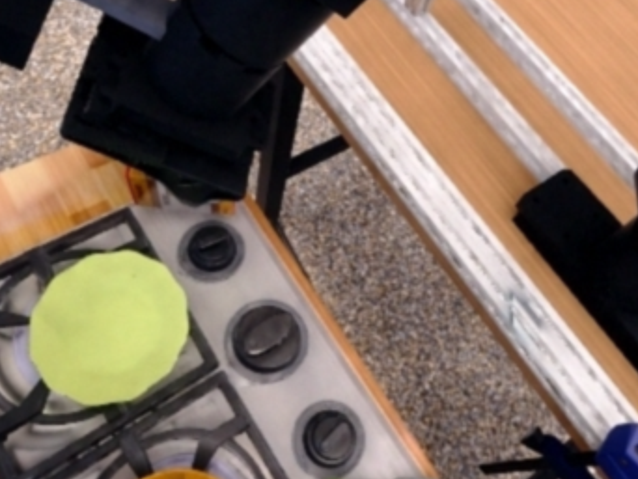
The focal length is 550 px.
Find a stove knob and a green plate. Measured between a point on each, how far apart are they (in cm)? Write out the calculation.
Stove knob: pixel (260, 327), depth ≈ 37.6 cm
Green plate: pixel (124, 349), depth ≈ 35.1 cm
Offset in the image plane ≈ 8.2 cm
Depth offset = 37.6 − 35.1 = 2.5 cm
Straight-line distance = √(offset in the image plane² + depth offset²) = √(8.2² + 2.5²) = 8.6 cm
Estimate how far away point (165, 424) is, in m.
0.357
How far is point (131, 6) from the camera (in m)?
0.251
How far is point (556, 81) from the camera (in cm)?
56.7
